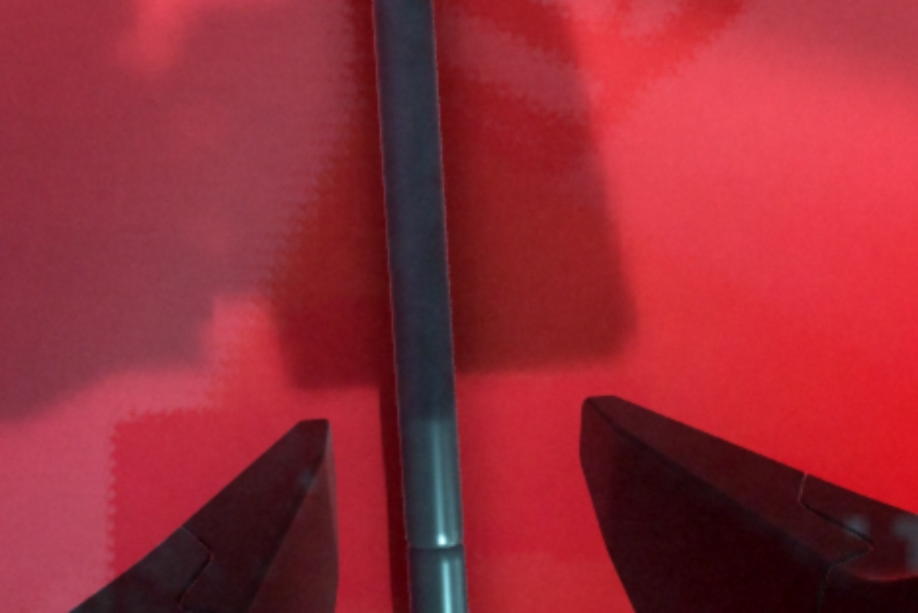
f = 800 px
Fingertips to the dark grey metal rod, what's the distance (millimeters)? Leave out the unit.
34
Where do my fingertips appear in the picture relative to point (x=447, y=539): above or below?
Above
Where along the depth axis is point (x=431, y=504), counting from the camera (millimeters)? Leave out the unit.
146
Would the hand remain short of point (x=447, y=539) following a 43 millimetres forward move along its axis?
No
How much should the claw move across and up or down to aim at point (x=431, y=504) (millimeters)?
left: 1, down: 27
